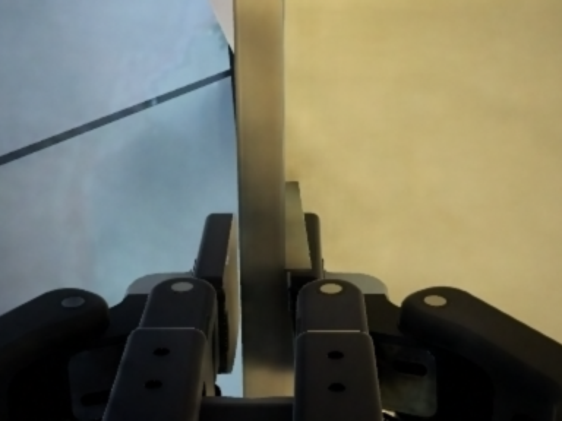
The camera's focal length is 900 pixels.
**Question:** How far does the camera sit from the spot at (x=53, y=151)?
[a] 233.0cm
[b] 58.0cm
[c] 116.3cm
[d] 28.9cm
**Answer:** [c] 116.3cm

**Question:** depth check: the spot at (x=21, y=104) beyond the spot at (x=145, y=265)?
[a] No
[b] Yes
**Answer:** [a] No

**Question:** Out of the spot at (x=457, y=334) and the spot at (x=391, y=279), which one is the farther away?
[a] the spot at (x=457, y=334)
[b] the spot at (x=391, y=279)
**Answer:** [b] the spot at (x=391, y=279)

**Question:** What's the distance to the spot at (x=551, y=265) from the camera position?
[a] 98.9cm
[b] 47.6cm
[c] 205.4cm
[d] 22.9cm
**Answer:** [d] 22.9cm

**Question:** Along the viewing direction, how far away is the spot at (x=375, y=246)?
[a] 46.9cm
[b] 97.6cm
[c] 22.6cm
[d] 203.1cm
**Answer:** [c] 22.6cm

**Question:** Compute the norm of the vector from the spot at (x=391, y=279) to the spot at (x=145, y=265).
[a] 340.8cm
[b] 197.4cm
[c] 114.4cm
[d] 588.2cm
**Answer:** [c] 114.4cm

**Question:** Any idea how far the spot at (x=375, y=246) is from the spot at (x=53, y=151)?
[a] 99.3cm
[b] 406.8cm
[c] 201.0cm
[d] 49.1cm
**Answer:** [a] 99.3cm

